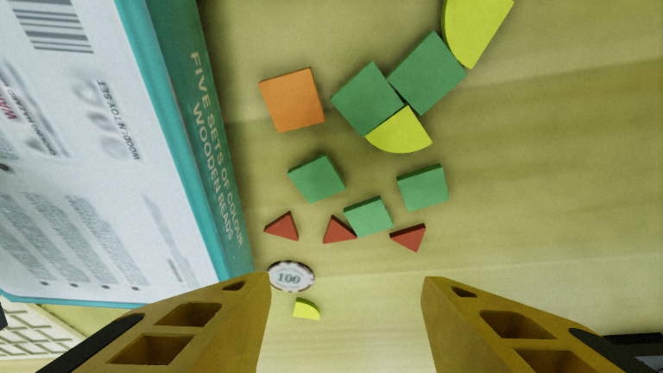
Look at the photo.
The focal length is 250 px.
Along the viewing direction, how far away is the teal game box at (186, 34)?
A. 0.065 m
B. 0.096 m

B

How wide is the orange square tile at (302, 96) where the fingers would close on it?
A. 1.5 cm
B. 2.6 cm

B

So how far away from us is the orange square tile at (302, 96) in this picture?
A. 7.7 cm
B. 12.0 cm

B

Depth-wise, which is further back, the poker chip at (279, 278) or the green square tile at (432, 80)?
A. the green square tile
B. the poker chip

B

